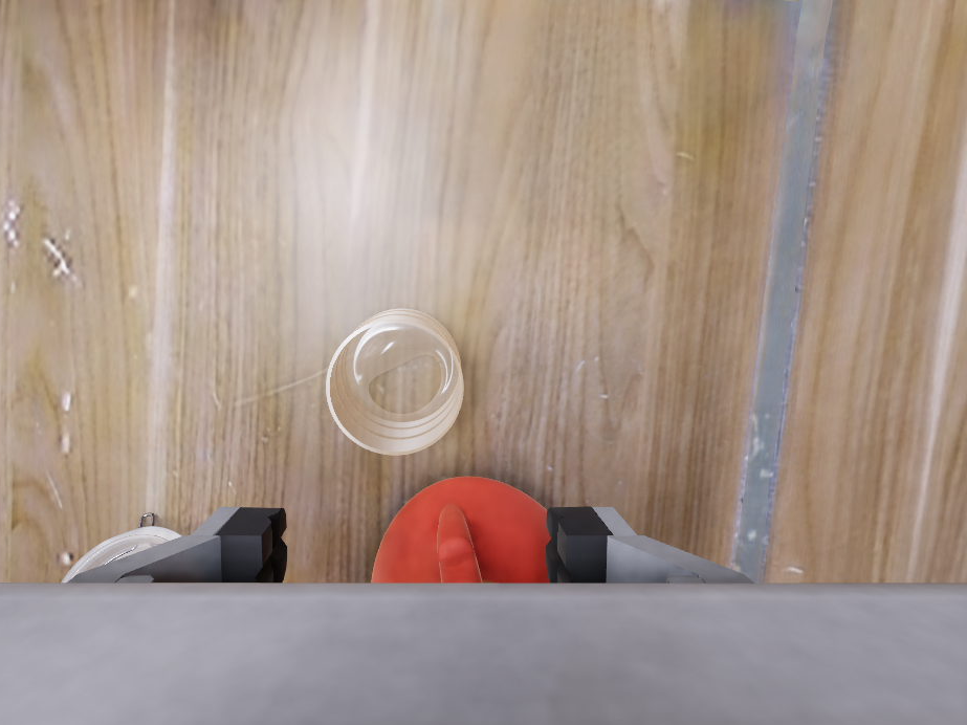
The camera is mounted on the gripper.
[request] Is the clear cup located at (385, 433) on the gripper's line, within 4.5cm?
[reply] yes
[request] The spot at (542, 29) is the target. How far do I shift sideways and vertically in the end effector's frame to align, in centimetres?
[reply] right by 6.4, up by 20.2
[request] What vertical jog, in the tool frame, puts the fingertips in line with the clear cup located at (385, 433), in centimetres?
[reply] down by 1.3
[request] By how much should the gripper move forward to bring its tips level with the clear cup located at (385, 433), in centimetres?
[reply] 13.7
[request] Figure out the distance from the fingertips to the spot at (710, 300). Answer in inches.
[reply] 9.7
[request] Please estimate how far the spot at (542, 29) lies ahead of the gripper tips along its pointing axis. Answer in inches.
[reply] 6.9
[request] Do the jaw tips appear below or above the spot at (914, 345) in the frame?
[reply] below
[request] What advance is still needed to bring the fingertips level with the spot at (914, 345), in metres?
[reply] 0.177
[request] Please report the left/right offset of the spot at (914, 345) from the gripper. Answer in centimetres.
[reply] right by 28.3
